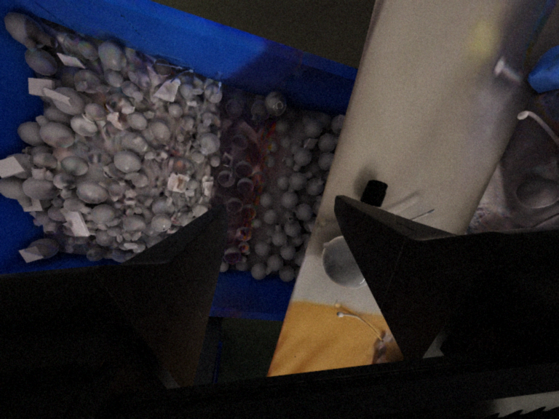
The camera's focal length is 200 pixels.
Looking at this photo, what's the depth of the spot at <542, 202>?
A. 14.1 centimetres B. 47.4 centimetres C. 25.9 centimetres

A

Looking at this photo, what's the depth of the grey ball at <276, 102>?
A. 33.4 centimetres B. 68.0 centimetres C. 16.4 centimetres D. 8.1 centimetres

A

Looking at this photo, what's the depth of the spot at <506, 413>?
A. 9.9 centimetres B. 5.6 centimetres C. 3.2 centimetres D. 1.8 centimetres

C

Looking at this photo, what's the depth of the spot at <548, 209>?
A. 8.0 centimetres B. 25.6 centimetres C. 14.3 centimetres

C

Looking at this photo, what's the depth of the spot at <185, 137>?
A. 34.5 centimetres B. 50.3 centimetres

A

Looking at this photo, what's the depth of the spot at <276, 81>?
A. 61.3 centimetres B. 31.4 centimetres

B

